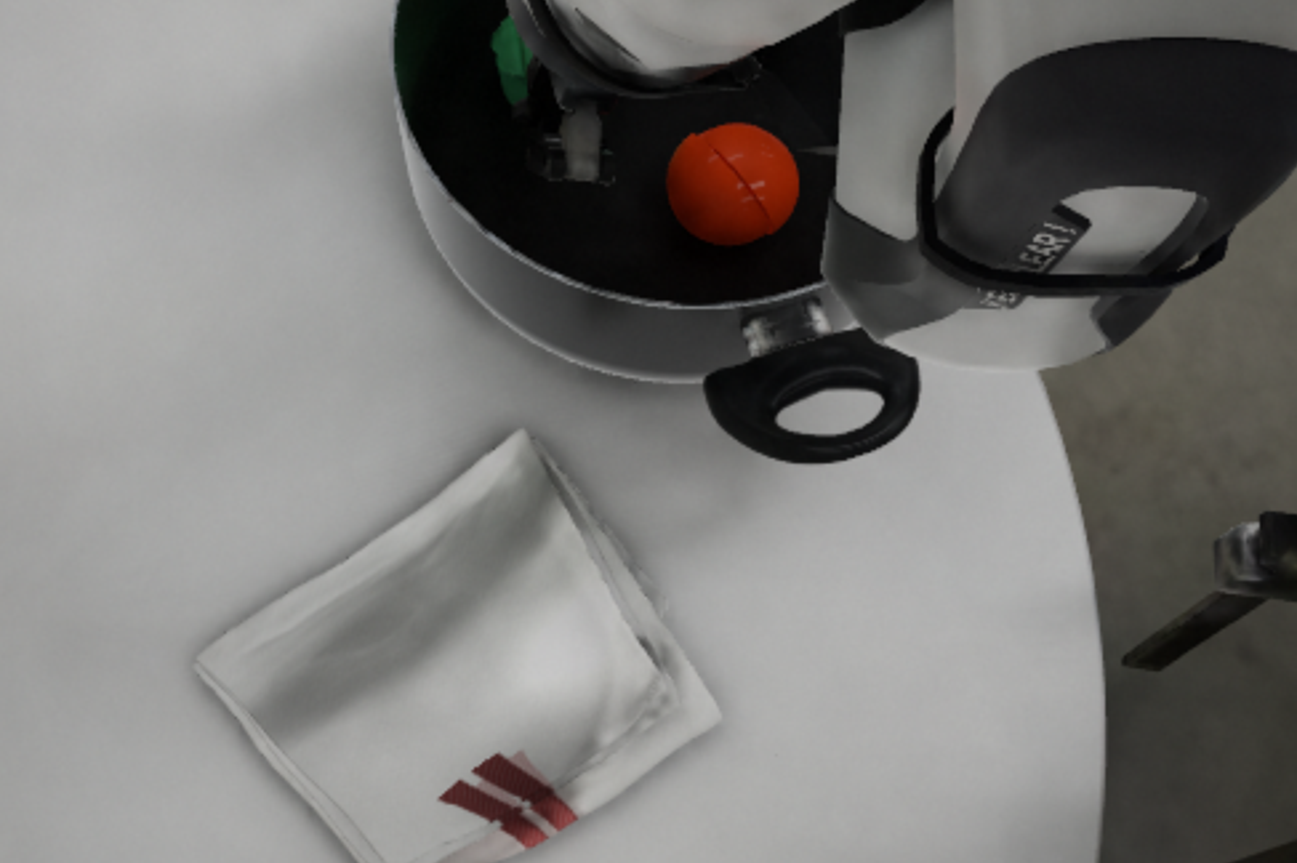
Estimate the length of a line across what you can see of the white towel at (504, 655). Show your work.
Physical span ≈ 15.9 cm
Endpoints: (303, 796), (636, 564)
Span in pixels = √((636 - 303)² + (796 - 564)²) = 406 px
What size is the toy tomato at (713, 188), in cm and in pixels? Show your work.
Physical span ≈ 5.8 cm
Endpoints: (669, 200), (796, 168)
Span in pixels = √((796 - 669)² + (200 - 168)²) = 131 px
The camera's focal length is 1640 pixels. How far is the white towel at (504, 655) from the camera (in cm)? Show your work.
Depth = focal length · physical span / span in pixels = 1640 · 15.9 / 406 = 64.2 cm
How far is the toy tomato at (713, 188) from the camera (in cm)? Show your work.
Depth = focal length · physical span / span in pixels = 1640 · 5.8 / 131 = 72.6 cm
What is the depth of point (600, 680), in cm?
65.7
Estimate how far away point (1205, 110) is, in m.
0.273
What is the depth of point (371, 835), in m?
0.628
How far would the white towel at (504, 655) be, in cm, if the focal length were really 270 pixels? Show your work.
Depth = focal length · physical span / span in pixels = 270 · 15.9 / 406 = 10.6 cm
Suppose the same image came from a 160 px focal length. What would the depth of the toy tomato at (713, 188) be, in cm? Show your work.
Depth = focal length · physical span / span in pixels = 160 · 5.8 / 131 = 7.1 cm
